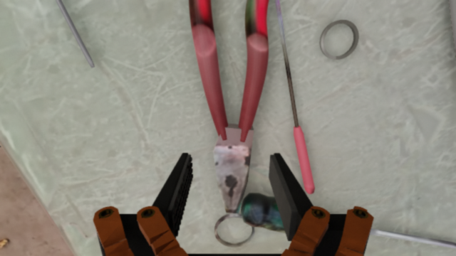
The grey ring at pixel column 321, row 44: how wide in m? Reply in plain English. I'd say 0.031 metres.
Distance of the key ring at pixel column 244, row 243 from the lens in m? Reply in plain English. The key ring at pixel column 244, row 243 sits about 0.258 metres away.
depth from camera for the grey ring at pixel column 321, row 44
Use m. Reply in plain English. 0.187 metres from the camera.
